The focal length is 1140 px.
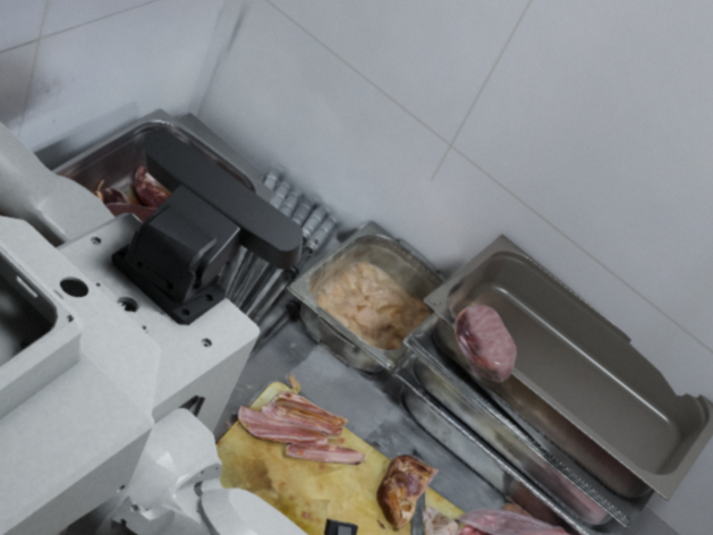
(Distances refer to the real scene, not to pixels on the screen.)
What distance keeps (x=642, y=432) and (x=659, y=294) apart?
0.268 meters

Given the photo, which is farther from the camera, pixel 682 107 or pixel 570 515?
pixel 570 515

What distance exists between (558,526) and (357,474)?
375mm

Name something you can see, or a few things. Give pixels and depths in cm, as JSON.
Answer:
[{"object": "brown meat chunk", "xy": [398, 493], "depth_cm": 205.5}, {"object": "steel pan", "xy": [621, 446], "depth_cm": 214.7}]

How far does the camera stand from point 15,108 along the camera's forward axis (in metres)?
2.138

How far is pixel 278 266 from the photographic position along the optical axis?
1.035 metres

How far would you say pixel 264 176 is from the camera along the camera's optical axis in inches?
103.53

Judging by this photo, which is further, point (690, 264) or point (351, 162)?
point (351, 162)

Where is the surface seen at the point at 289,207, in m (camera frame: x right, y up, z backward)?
(-0.149, 0.133, -2.532)

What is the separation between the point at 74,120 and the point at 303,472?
2.876 feet

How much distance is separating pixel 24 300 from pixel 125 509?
218 mm

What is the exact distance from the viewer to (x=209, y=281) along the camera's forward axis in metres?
1.037

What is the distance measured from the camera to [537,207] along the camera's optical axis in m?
2.226

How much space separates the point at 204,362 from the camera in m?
1.001

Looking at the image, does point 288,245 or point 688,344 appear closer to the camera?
point 288,245

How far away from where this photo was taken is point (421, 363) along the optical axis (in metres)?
2.183

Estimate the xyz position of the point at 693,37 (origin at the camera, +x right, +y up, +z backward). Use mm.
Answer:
(554, 379, -1915)

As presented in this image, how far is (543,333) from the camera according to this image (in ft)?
7.501
